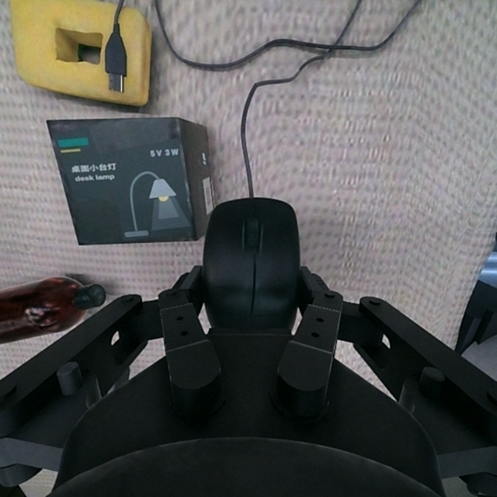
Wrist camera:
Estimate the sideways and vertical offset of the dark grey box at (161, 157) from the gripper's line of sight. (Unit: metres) left: 0.073 meters; up: 0.082 meters
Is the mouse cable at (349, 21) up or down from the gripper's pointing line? up
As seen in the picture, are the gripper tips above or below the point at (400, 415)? above
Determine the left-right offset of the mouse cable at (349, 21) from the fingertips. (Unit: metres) right: 0.088 meters
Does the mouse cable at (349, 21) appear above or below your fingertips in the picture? above
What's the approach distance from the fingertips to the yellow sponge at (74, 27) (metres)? 0.095 meters
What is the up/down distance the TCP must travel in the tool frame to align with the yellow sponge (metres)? up: 0.186 meters
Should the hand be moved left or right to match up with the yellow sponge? left
